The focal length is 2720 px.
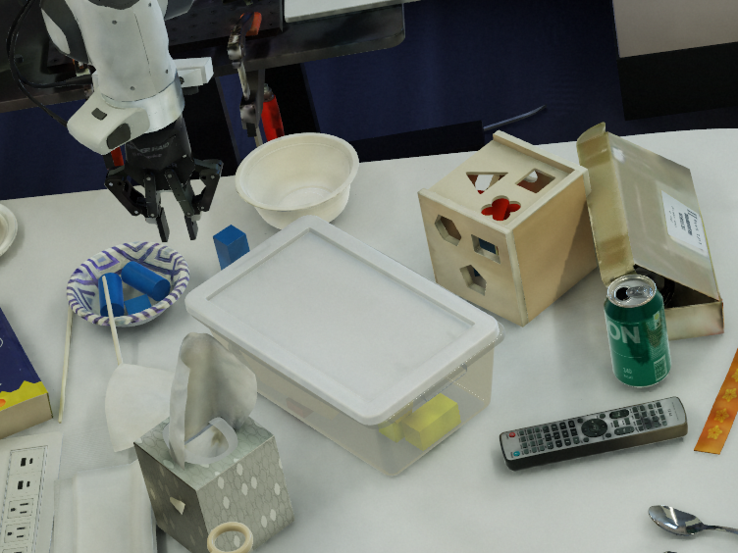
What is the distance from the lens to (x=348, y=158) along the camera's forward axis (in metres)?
3.360

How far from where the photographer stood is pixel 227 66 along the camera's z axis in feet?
11.144

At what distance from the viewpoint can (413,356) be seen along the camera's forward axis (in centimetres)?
294.8

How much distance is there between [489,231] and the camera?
3075mm

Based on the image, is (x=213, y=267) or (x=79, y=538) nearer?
(x=79, y=538)

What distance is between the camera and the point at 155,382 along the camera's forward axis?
123.32 inches

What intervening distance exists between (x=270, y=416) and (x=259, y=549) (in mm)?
213

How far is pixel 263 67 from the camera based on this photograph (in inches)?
133.82

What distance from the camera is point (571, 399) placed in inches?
119.32

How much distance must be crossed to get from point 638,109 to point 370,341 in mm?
1775

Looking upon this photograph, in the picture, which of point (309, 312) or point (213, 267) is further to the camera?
point (213, 267)

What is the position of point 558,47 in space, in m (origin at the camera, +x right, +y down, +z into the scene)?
(0.340, -0.410, 4.875)

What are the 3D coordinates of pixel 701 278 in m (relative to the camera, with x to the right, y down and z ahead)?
(0.374, 0.003, 3.061)

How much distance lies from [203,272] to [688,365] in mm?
634

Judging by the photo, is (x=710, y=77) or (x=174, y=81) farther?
(x=710, y=77)

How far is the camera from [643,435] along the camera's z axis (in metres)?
2.937

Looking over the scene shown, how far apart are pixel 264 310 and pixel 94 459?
260 mm
